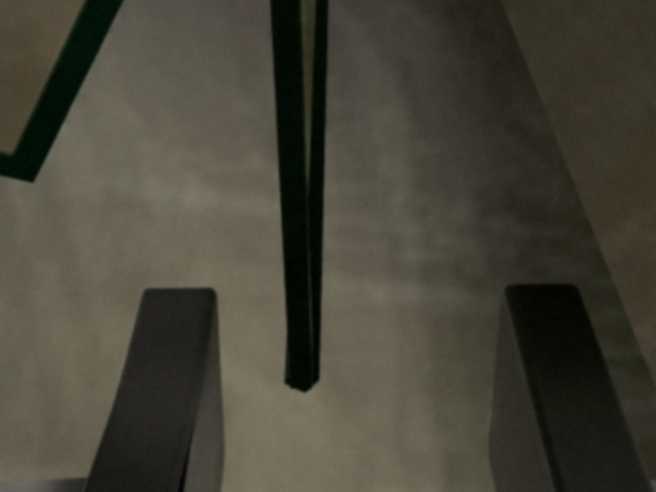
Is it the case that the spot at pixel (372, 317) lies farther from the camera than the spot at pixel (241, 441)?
yes
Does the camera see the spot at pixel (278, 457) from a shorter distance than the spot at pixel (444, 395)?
yes
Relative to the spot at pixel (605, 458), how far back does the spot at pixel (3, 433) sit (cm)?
11.8
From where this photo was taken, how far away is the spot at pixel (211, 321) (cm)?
10.5
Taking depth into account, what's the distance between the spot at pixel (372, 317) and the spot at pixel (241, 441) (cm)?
6.8
